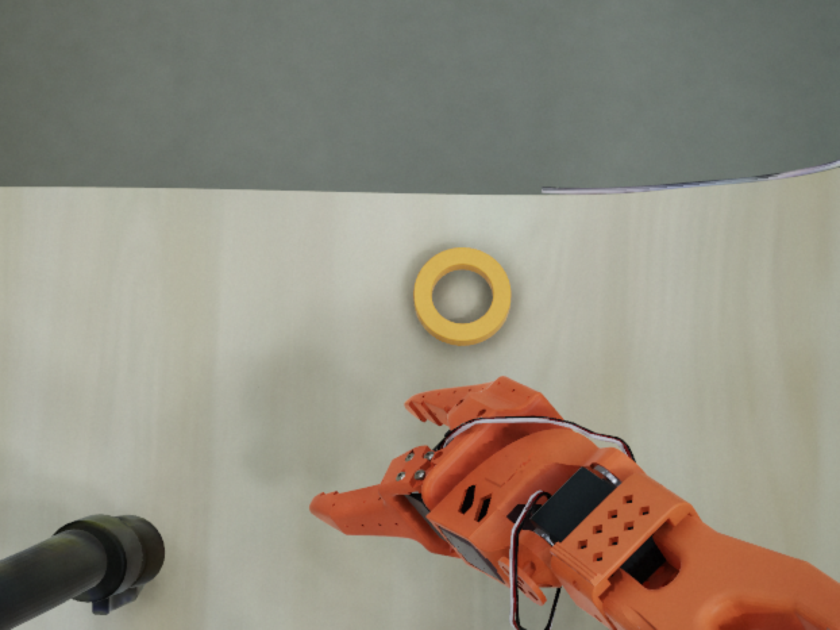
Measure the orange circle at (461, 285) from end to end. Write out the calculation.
Actual size ~ 4.3 cm
Edges: (461, 247), (461, 345)
Apparent size = 345 - 247 = 98 px
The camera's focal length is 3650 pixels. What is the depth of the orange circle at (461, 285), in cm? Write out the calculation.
Depth = focal length * actual size / apparent size = 3650 * 4.3 / 98 = 160.2 cm
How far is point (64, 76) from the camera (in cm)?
241.7
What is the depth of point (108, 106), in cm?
241.1
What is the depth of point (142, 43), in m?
2.422
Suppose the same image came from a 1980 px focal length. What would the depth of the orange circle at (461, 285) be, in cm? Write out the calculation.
Depth = focal length * actual size / apparent size = 1980 * 4.3 / 98 = 86.9 cm
